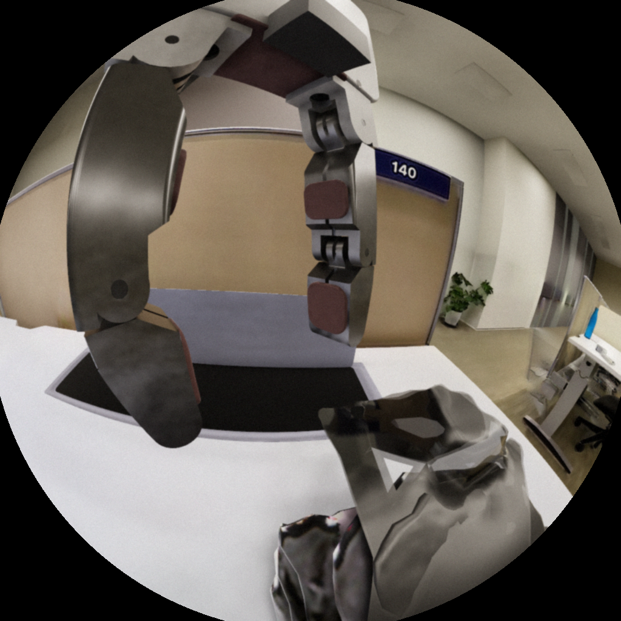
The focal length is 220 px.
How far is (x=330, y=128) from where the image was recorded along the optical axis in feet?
0.314

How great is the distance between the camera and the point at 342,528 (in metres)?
0.084

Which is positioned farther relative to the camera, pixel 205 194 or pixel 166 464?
pixel 205 194

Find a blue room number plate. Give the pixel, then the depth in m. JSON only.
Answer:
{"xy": [427, 178], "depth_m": 0.309}

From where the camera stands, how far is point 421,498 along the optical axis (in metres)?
0.076

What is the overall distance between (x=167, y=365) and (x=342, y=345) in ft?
0.917

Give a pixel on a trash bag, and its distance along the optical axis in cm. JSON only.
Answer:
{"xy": [447, 439], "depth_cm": 9.0}

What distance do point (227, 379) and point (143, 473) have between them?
0.551 feet

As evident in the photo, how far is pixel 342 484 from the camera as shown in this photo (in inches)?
6.18

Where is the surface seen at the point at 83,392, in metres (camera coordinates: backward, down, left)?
(-0.172, 0.112, 0.308)

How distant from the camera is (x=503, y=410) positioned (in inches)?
44.35

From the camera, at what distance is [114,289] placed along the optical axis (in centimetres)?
4.0

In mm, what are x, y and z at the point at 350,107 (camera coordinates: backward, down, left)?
(-83, -110, -22)

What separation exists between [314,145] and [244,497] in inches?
10.51

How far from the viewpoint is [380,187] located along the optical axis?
321 millimetres

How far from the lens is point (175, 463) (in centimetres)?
14.6

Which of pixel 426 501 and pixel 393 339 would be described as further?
pixel 393 339

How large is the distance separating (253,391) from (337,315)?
0.187m

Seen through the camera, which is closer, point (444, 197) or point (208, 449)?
point (208, 449)
